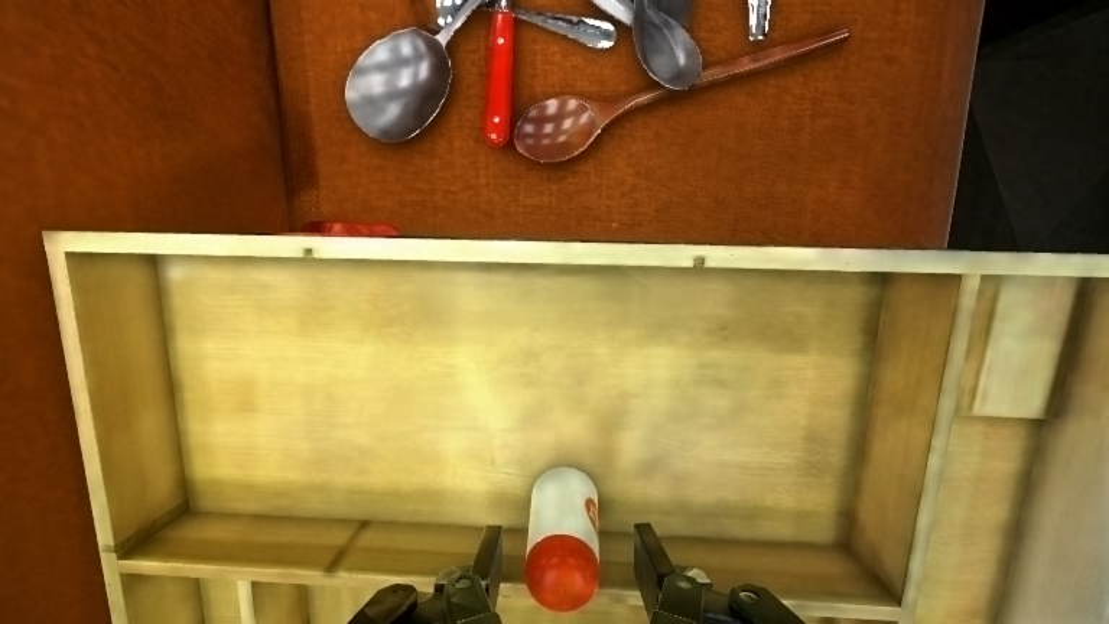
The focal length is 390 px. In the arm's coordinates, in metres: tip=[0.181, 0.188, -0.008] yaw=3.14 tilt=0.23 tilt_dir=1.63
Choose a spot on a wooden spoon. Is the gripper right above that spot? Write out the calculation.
Wooden spoon: at (555, 129)
Spot straight below the gripper: (565, 500)
Gap right in the picture ≈ -0.003 m
Gap up in the picture ≈ 0.211 m
Picture right, in the arm's axes = (cos(yaw), sin(yaw)) = (cos(3.14), sin(3.14)) = (-1.000, 0.002)
Picture up, in the arm's axes = (-sin(yaw), cos(yaw)) = (-0.002, -1.000)
Move = gap right * picture right + gap up * picture up = -0.003 * (-1.000, 0.002) + 0.211 * (-0.002, -1.000) = (0.003, -0.211) m
Target = tip + move = (0.181, 0.188) + (0.003, -0.211) = (0.184, -0.023) m
Length of the move = sqrt(0.003^2 + (-0.211)^2) = 0.211 m
Lined up (within 0.02 m)? 0.211 >= 0.02, so no
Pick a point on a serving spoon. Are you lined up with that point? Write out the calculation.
Serving spoon: at (399, 62)
Spot straight below the gripper: (565, 500)
Gap right in the picture ≈ -0.114 m
Gap up in the picture ≈ 0.257 m
Picture right, in the arm's axes = (cos(yaw), sin(yaw)) = (cos(3.14), sin(3.14)) = (-1.000, 0.002)
Picture up, in the arm's axes = (-sin(yaw), cos(yaw)) = (-0.002, -1.000)
Move = gap right * picture right + gap up * picture up = -0.114 * (-1.000, 0.002) + 0.257 * (-0.002, -1.000) = (0.113, -0.257) m
Target = tip + move = (0.181, 0.188) + (0.113, -0.257) = (0.294, -0.069) m
Length of the move = sqrt(0.113^2 + (-0.257)^2) = 0.281 m
Lined up (within 0.02 m)? 0.281 >= 0.02, so no
